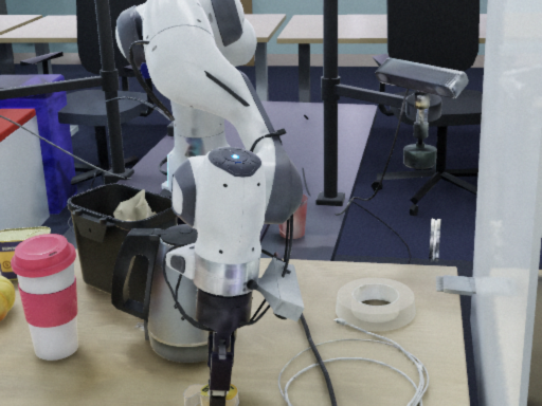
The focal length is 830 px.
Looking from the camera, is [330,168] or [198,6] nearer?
[198,6]

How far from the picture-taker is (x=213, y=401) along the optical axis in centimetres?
113.7

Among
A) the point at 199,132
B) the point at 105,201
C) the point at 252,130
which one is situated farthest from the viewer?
the point at 199,132

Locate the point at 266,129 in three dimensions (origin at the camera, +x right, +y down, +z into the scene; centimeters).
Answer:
(-0.7, -10.6, 120.1)

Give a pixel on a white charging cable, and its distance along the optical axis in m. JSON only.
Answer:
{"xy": [341, 320], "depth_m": 1.367}

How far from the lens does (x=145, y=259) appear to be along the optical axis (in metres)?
1.409

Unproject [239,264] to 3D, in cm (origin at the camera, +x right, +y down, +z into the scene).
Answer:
(-4.0, 7.9, 105.9)

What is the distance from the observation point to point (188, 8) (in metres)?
1.262

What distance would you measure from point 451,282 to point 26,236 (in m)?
0.778

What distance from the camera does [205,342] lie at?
1261 mm

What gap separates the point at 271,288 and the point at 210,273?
0.288ft

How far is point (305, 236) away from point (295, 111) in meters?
0.980

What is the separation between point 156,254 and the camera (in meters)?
1.272

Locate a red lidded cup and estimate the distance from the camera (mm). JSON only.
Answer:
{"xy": [38, 253], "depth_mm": 1241}

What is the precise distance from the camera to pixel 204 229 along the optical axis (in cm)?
105.3

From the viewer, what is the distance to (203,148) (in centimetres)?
177.2

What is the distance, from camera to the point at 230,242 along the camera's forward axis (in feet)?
3.437

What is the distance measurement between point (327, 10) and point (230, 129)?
795mm

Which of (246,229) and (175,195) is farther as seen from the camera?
(175,195)

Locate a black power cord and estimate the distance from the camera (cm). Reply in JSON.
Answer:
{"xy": [328, 379], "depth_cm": 120.0}
